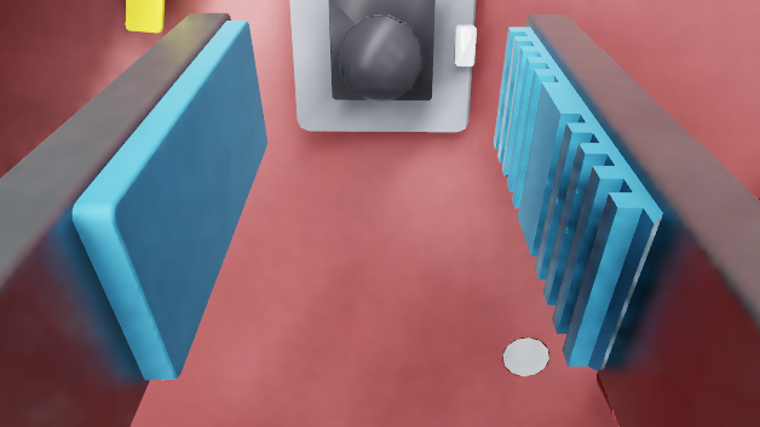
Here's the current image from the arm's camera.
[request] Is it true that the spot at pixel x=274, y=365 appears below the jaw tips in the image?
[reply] yes
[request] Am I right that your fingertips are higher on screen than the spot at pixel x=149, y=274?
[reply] yes
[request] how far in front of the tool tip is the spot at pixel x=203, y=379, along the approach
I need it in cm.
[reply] 1.2
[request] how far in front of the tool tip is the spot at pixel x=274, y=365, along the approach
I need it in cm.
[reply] 1.3
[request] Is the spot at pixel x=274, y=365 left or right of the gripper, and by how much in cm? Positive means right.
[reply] -3.2
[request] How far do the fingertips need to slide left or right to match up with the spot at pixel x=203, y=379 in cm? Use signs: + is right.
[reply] -5.2
